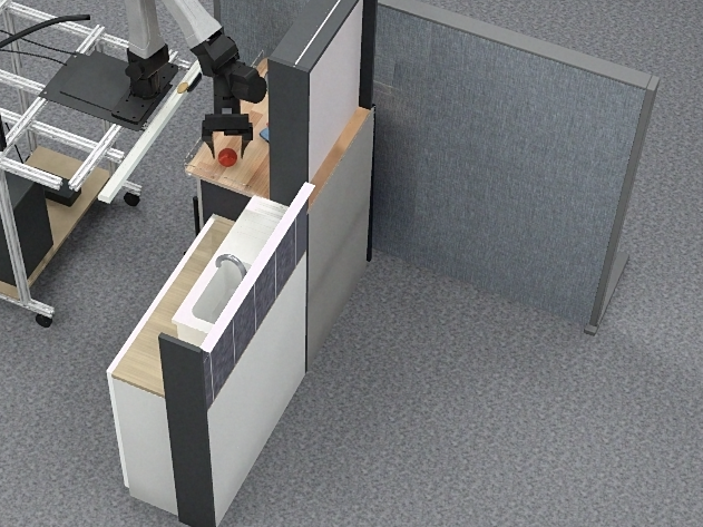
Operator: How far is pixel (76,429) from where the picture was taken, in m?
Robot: approx. 3.7 m
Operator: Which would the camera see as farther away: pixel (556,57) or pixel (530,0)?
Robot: pixel (530,0)
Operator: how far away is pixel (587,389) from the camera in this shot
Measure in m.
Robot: approx. 3.8 m
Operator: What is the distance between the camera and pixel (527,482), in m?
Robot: approx. 3.6 m
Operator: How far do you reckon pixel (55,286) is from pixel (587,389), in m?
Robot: approx. 1.3 m
